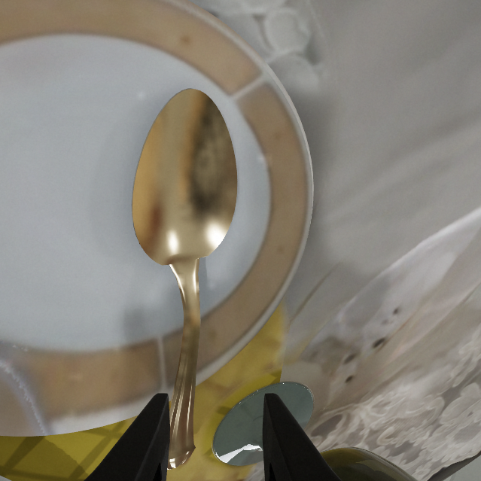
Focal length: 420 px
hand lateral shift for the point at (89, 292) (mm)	left 42
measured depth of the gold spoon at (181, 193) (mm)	133
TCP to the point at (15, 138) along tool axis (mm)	30
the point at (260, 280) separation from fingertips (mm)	58
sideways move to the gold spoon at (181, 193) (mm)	left 12
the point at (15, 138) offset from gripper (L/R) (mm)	left 52
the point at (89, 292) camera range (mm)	138
